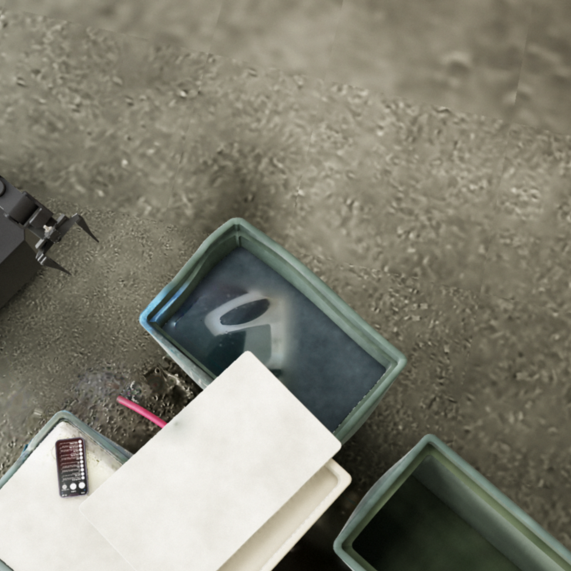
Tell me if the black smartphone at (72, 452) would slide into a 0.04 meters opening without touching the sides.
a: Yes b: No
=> b
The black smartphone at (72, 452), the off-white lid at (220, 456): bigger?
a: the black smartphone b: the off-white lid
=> b
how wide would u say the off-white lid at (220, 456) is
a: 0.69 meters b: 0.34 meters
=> b
